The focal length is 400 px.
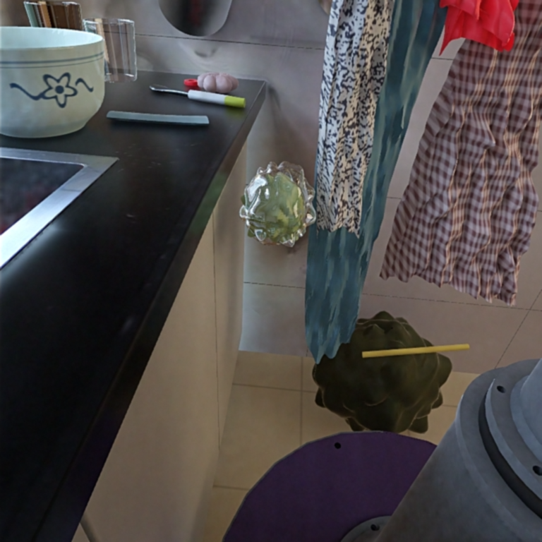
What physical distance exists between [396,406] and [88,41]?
91.3 cm

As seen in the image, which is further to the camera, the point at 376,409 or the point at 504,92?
the point at 376,409

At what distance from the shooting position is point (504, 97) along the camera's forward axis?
2.110ft

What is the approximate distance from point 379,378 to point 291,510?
1.293 feet

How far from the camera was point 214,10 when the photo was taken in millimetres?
686

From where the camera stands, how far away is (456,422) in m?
0.303

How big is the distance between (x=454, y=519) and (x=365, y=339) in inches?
26.40

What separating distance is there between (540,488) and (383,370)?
701 mm

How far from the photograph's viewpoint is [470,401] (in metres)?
0.312

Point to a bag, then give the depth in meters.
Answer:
(276, 188), 0.549 meters

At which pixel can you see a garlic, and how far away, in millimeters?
(213, 84), 679 millimeters

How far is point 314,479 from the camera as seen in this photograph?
669mm

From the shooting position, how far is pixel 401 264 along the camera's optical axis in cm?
74.2

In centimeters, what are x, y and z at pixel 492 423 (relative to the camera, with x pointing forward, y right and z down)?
(27.3, 15.3, 10.5)

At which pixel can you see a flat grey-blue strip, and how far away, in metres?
[140, 117], 0.530 metres

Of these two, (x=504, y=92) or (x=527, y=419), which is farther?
(x=504, y=92)

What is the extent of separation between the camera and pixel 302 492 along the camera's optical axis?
2.135 ft

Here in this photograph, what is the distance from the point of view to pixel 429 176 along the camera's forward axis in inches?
27.28

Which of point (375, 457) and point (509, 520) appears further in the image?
point (375, 457)

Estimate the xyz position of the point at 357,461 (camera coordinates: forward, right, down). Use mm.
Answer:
(699, 152, 336)
